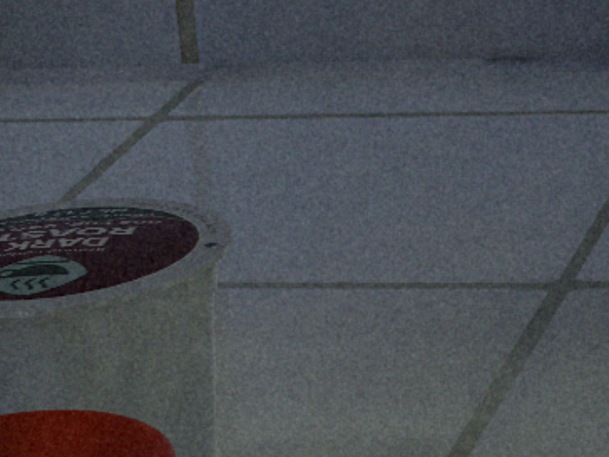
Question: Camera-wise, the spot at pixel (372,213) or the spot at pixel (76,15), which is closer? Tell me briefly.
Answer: I'd say the spot at pixel (372,213).

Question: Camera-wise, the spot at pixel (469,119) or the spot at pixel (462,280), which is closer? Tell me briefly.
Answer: I'd say the spot at pixel (462,280).

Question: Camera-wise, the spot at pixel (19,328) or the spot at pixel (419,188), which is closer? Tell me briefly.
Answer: I'd say the spot at pixel (19,328).

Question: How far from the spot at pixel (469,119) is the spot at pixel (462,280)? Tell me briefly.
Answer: Around 0.106 m, point to point.

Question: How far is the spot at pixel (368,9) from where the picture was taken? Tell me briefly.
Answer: I'd estimate 0.717 m.

